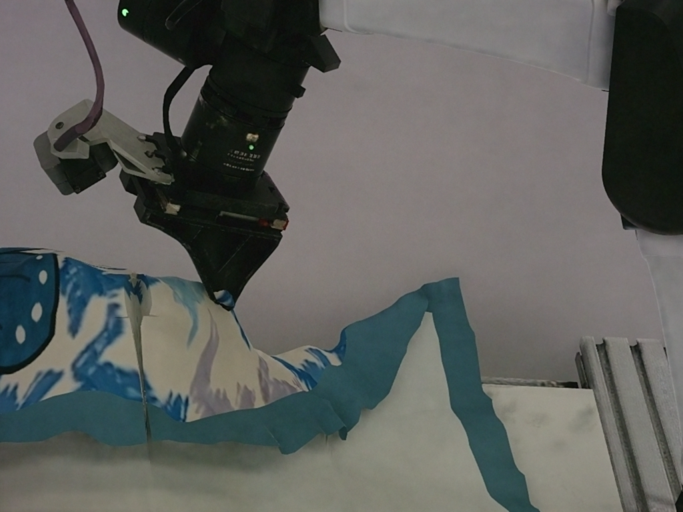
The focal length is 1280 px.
Prompt: Which is the more faraway one, the spot at column 477, row 371 or the spot at column 10, row 387? Answer in a sentence.
Response: The spot at column 477, row 371 sits farther back.

Prompt: Depth estimate for the spot at column 242, row 51, please. Answer in a sentence.
Response: I'd estimate 777 millimeters.

Prompt: How far is the spot at column 655, row 8 from where the picture was taken? Answer in a sentence.
Response: It's about 610 millimeters away.

